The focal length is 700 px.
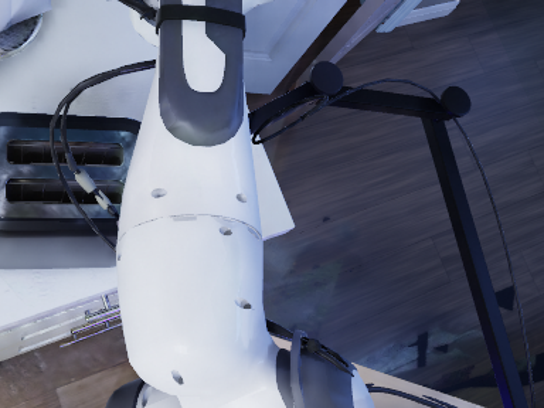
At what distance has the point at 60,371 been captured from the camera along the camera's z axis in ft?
5.789

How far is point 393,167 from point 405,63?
39.6 centimetres

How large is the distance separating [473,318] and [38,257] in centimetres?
167.7

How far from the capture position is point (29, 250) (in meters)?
0.829

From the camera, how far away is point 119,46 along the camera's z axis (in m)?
1.069

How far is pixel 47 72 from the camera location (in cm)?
101.7

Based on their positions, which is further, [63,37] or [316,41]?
[316,41]

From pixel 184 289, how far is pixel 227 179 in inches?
3.47

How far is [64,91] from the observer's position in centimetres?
101.8

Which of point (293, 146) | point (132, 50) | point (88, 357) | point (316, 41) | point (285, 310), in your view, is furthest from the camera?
point (316, 41)

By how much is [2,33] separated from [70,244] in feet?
1.158

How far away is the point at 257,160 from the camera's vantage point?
1.096 metres

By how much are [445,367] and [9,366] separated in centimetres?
125.6

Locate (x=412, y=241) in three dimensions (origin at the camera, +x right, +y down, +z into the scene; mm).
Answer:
(443, 118, 2238)

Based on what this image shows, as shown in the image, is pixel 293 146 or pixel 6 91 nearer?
pixel 6 91

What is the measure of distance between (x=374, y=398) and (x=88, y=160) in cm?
67.5

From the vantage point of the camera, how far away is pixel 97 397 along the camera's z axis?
1779 millimetres

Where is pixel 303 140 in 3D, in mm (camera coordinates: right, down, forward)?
(99, -197, 2203)

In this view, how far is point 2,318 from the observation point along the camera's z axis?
0.902 m

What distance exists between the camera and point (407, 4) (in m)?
2.272

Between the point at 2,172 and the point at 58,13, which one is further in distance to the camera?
the point at 58,13

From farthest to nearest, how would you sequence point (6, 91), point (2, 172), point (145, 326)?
point (6, 91)
point (2, 172)
point (145, 326)

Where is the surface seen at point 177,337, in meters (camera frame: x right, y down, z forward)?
(-0.062, 0.088, 0.458)
